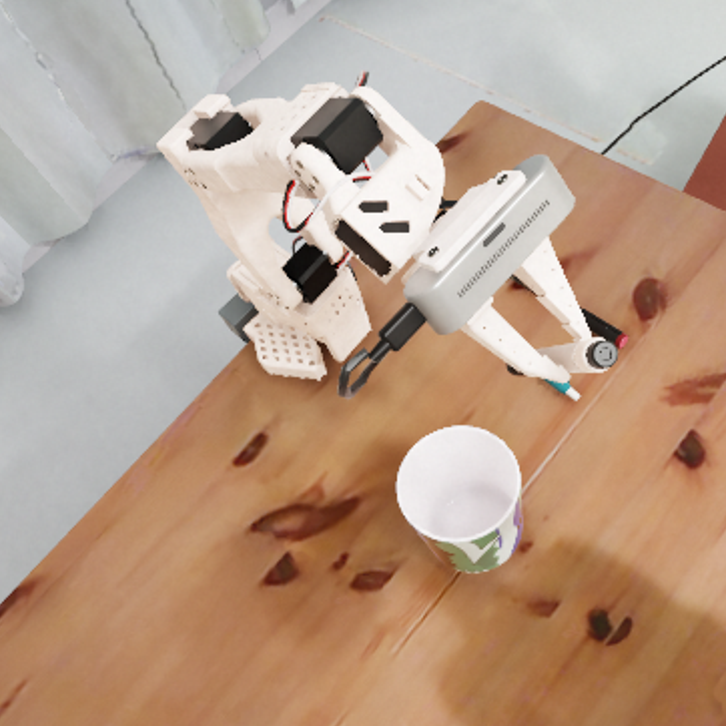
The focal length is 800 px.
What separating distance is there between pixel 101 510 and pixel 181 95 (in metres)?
1.403

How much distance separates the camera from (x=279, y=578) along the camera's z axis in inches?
24.33

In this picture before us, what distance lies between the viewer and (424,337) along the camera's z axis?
0.699 metres

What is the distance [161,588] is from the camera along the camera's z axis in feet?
2.103

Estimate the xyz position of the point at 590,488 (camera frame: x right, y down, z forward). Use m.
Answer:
(0.174, 0.096, 0.588)

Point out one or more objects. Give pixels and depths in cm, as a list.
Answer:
- white marker (594, 351): 37.3 cm
- patterned cup (456, 500): 60.4 cm

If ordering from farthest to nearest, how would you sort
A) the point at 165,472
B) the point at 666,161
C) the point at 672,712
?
the point at 666,161 → the point at 165,472 → the point at 672,712

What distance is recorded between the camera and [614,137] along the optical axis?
172.9 cm

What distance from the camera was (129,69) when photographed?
1793 millimetres

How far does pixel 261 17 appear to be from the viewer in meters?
2.060

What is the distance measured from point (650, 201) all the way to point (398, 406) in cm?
29.4

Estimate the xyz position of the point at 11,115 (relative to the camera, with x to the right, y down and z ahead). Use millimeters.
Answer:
(-680, -475, 1702)

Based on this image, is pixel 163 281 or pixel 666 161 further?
pixel 163 281

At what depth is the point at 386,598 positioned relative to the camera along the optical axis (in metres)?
0.586

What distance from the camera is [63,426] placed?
171.2cm

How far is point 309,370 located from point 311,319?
8.8 cm

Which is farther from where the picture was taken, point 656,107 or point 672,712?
point 656,107

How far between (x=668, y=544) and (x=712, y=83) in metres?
1.498
